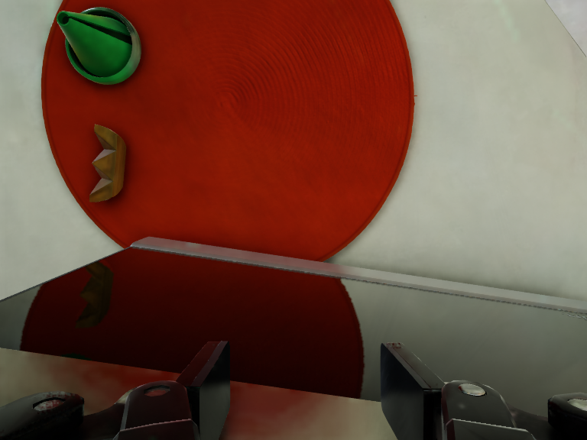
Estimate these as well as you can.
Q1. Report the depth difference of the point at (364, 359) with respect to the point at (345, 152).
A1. Approx. -20.4 cm

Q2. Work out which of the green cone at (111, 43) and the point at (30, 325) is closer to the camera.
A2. The point at (30, 325)

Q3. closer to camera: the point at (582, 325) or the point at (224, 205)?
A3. The point at (582, 325)

